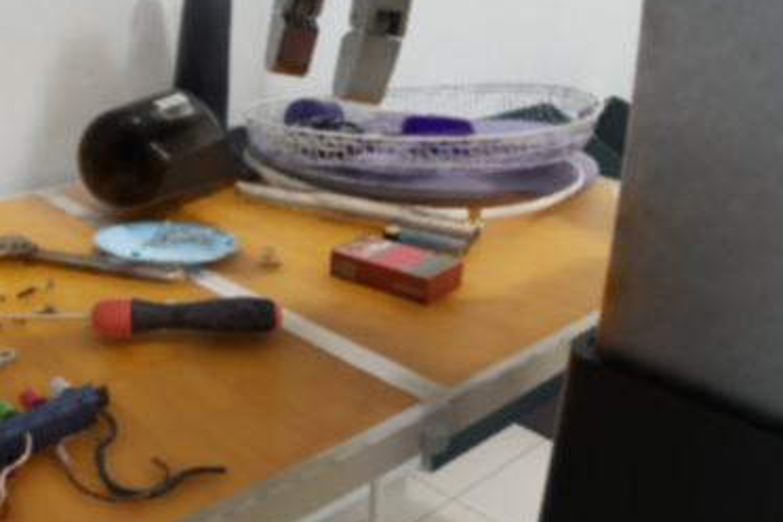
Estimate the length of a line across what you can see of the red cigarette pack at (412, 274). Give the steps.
True size: about 10.4 cm
Opposite edges: (330, 252), (458, 287)
Size in pixels = sqrt((458 - 330)^2 + (287 - 252)^2) = 133 px
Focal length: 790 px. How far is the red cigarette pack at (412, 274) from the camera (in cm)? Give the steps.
Distance from the camera = focal length * true size / size in pixels = 790 * 10.4 / 133 = 61.8 cm
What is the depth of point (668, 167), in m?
0.31
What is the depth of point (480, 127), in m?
1.06
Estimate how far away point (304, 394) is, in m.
0.46
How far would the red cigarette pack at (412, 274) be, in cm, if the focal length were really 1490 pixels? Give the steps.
Distance from the camera = focal length * true size / size in pixels = 1490 * 10.4 / 133 = 116.5 cm
